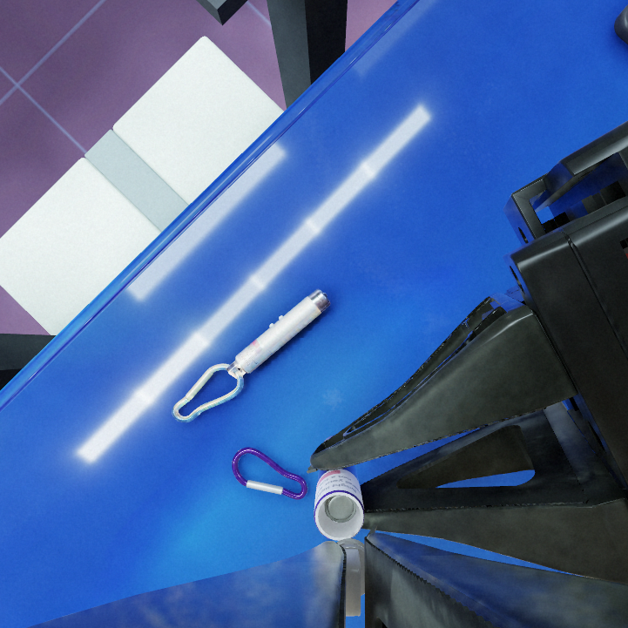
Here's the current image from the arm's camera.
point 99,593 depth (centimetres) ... 24
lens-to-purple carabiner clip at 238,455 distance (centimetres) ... 24
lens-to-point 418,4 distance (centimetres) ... 26
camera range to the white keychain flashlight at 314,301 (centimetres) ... 23
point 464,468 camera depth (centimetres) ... 12
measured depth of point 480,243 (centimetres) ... 24
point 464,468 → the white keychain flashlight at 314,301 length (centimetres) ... 13
